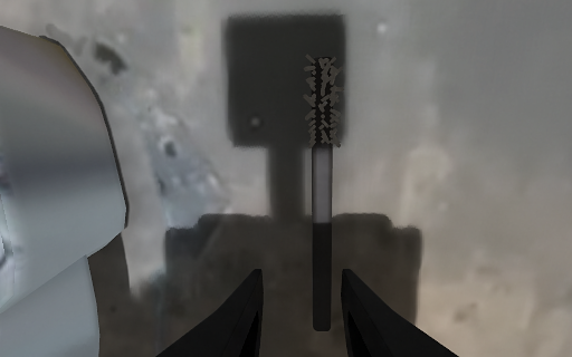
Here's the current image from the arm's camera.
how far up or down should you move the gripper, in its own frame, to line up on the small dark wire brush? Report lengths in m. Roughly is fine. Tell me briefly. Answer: Should be 0.03 meters up.
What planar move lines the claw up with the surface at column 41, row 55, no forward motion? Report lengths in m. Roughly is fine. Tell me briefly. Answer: It needs 0.09 meters to the left and 0.08 meters up.
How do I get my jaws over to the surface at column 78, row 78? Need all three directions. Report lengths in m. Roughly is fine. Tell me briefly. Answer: Move the gripper 0.08 meters to the left, 0.07 meters up and 0.02 meters forward.
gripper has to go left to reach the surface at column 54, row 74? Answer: yep
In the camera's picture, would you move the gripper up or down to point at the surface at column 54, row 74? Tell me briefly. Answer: Go up.
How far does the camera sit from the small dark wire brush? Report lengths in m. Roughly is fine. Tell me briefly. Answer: That's 0.11 meters.
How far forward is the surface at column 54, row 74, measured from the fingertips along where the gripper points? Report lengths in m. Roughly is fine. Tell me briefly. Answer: Roughly 0.01 meters ahead of the tips.
